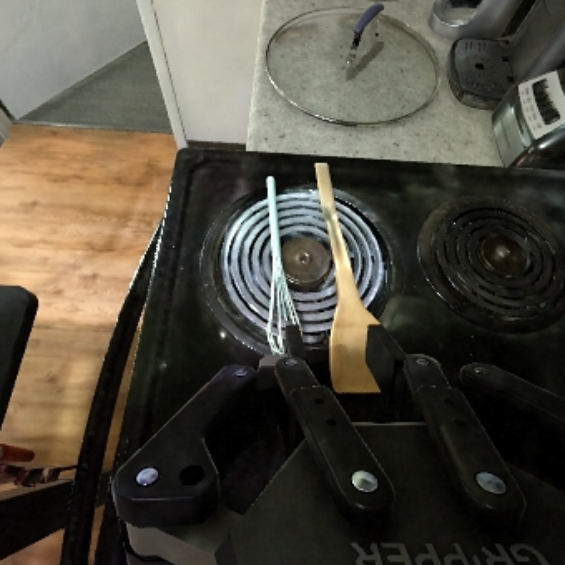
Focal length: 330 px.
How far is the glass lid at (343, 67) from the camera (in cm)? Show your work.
True size ≈ 30.9 cm
Endpoints: (267, 74), (439, 59)
Size in the image = √((439 − 267)² + (74 − 59)²) = 173 px
Distance = focal length × true size ÷ size in the image = 330 × 30.9 ÷ 173 = 58.9 cm
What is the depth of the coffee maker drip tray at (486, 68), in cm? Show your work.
True size ≈ 9.4 cm
Endpoints: (456, 68), (509, 68)
Size in the image = 509 − 456 = 53 px
Distance = focal length × true size ÷ size in the image = 330 × 9.4 ÷ 53 = 58.5 cm
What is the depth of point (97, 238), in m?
1.450
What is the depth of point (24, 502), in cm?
50.1
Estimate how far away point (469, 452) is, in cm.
7.4
